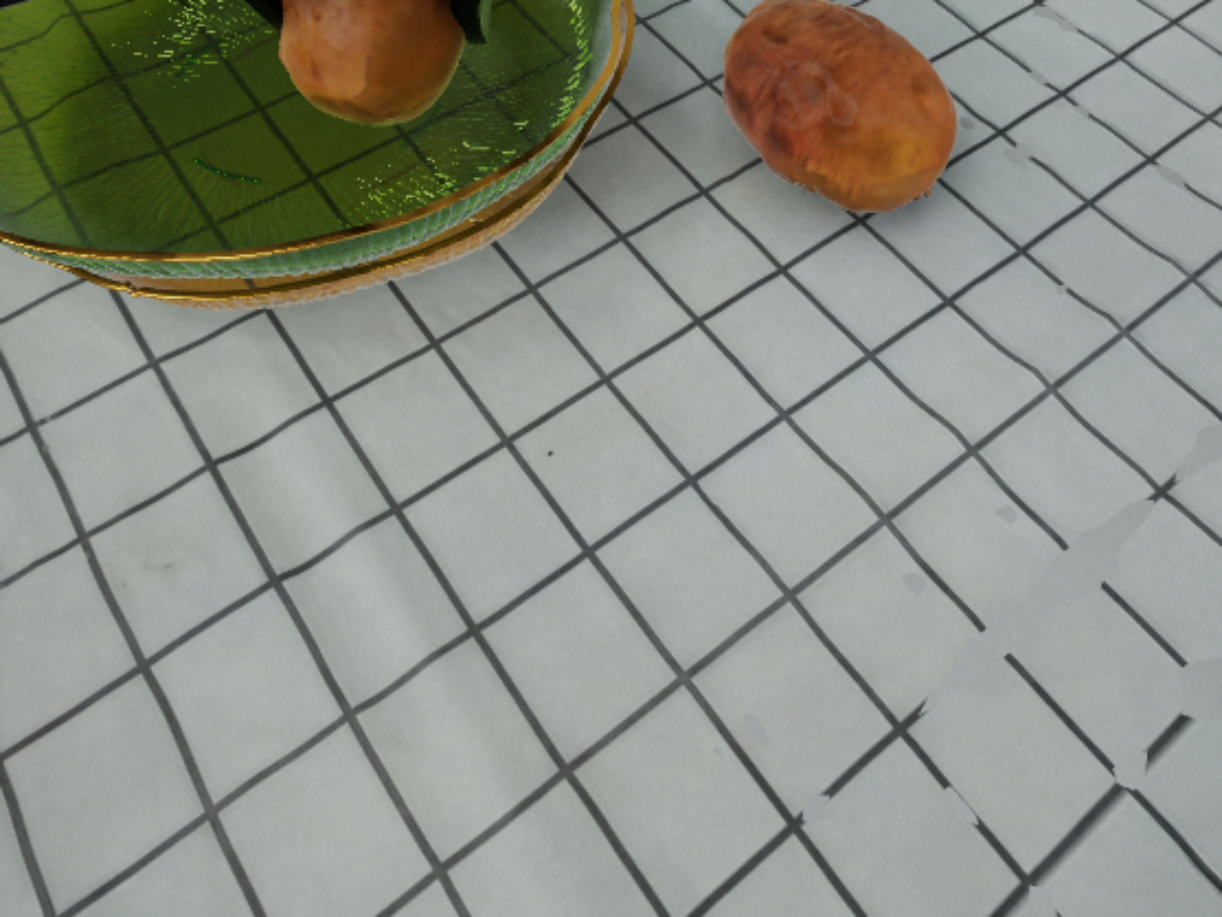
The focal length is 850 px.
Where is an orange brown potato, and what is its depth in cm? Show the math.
Location: (839, 82)
Edge pixels: (726, 47), (949, 159)
Size in the image = sqrt((949 - 726)**2 + (159 - 47)**2) = 250 px
True size ~ 8.9 cm
Depth = focal length * true size / size in the image = 850 * 8.9 / 250 = 30.3 cm
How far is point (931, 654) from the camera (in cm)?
24.5
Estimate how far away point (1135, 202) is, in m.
0.333
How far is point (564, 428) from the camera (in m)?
0.278
